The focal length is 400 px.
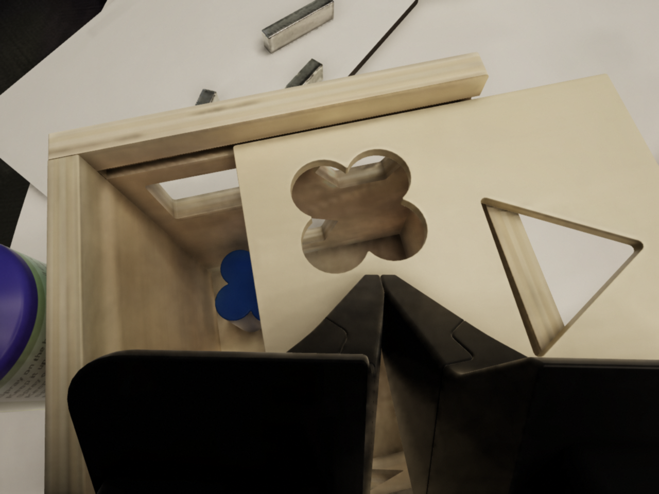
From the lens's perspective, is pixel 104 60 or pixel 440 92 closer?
pixel 440 92

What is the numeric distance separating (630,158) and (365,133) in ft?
0.281

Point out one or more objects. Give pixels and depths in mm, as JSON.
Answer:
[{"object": "metal bar", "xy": [274, 34], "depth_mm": 293}]

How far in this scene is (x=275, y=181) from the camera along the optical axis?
0.129 meters

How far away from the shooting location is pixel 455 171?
129mm

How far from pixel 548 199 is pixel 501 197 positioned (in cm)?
1.4

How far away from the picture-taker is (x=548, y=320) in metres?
0.118

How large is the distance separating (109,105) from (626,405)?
0.340 m

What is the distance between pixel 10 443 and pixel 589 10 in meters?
0.503

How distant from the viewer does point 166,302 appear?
0.166m

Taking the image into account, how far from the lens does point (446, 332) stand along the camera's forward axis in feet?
0.230

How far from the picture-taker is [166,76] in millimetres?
301

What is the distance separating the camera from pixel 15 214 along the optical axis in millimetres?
1135

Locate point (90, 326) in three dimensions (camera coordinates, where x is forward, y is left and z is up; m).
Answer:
(0.108, 0.065, -0.022)

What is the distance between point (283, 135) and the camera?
0.141m

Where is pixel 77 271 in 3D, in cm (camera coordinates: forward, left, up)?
(10.9, 6.9, -0.7)

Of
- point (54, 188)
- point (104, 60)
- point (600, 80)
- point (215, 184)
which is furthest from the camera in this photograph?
point (104, 60)

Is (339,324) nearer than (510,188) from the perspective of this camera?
Yes
